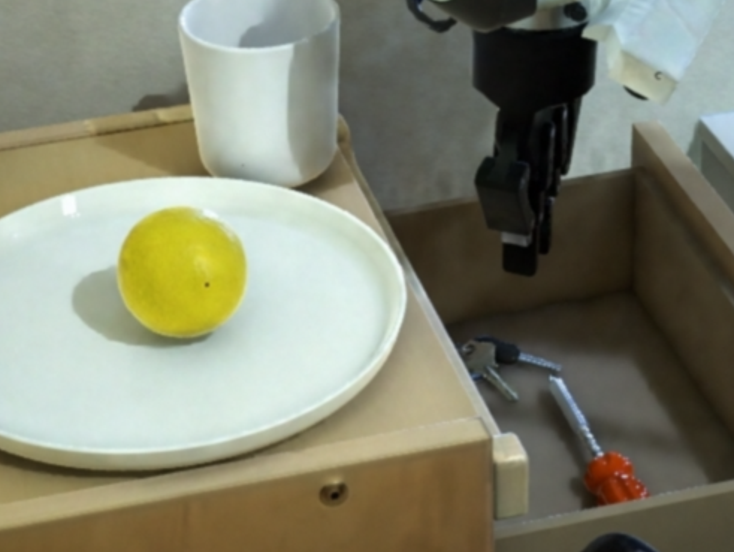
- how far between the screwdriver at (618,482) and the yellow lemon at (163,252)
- approx. 1 ft
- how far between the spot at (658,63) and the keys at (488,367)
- approx. 1 ft
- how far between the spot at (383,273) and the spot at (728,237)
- approx. 1 ft
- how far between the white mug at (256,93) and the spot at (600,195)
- approx. 1 ft
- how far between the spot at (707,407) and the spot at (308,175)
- approx. 1 ft
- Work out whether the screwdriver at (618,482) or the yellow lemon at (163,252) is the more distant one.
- the screwdriver
